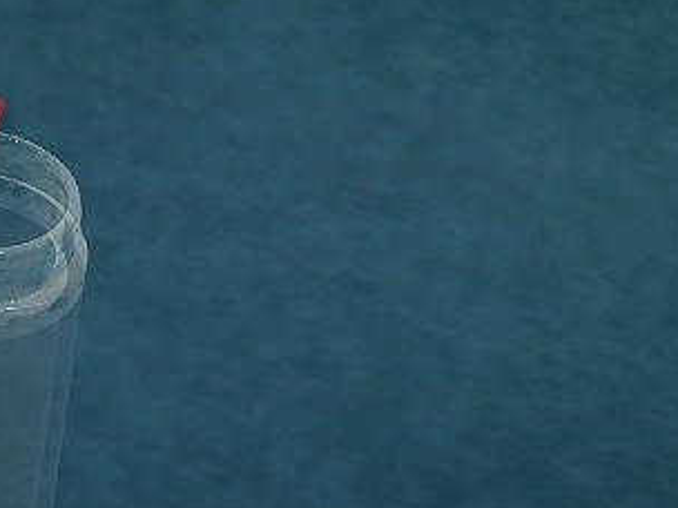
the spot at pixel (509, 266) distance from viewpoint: 1.20 metres
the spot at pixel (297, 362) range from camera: 1.14 metres
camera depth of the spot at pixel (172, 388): 1.11 metres
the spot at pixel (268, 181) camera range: 1.22 metres
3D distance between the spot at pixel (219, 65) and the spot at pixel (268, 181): 0.08 metres
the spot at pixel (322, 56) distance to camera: 1.29 metres
